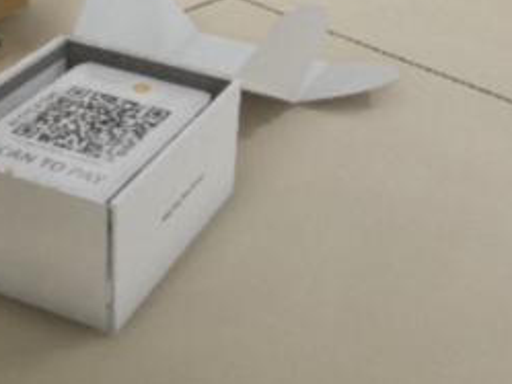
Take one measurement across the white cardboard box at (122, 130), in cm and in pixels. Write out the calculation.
Actual size ~ 15.2 cm
Endpoints: (44, 45), (207, 223)
Apparent size = sqrt((207 - 44)**2 + (223 - 45)**2) = 241 px
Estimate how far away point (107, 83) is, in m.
0.590
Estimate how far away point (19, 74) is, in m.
0.576
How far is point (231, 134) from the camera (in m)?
0.587
